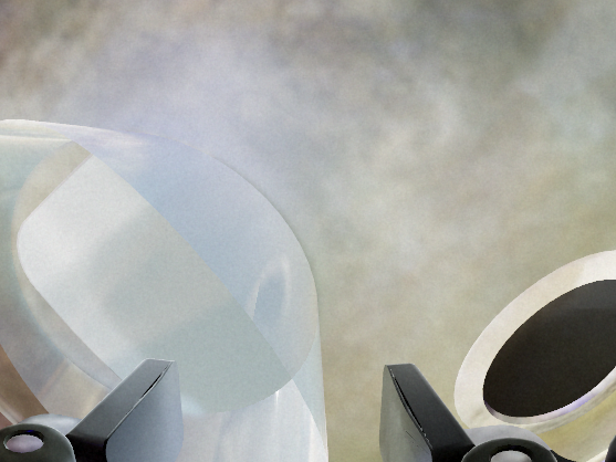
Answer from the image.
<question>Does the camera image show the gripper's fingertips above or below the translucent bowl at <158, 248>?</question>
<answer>Below.</answer>
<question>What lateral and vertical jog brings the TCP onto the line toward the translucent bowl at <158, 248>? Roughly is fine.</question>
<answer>0.04 m left, 0.03 m up.</answer>
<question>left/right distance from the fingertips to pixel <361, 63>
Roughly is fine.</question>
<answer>0.02 m right.</answer>
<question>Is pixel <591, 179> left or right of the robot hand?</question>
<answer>Right.</answer>
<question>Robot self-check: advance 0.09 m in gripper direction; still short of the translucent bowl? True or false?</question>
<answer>False.</answer>
